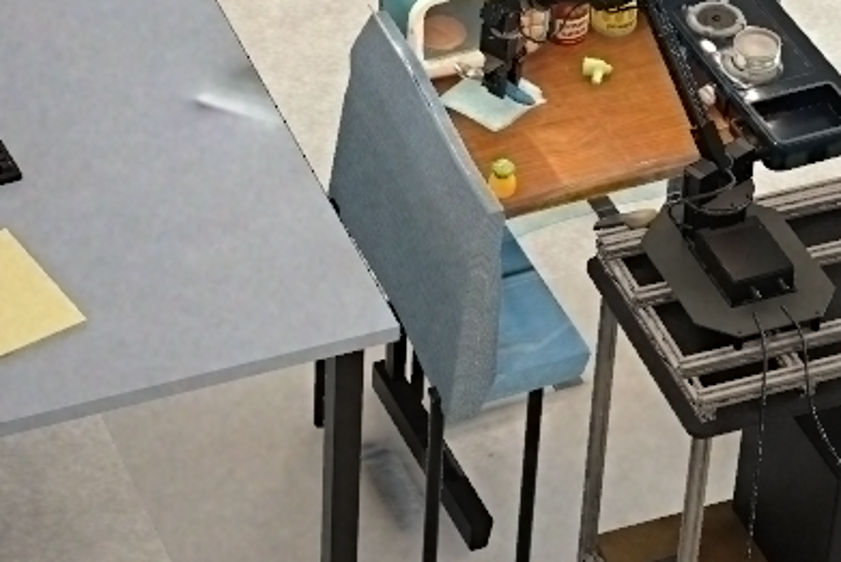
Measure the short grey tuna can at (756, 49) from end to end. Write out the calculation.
Real size ≈ 6.9 cm
Edges: (733, 49), (780, 49)
Size in pixels = 780 − 733 = 47 px
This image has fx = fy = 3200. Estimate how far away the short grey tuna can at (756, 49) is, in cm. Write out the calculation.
Depth = focal length × real size ÷ size in pixels = 3200 × 6.9 ÷ 47 = 469.8 cm
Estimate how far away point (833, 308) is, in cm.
422.3
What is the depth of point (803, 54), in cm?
457.9
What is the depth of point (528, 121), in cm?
448.8
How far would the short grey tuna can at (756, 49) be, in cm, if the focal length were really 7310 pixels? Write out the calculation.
Depth = focal length × real size ÷ size in pixels = 7310 × 6.9 ÷ 47 = 1073.2 cm
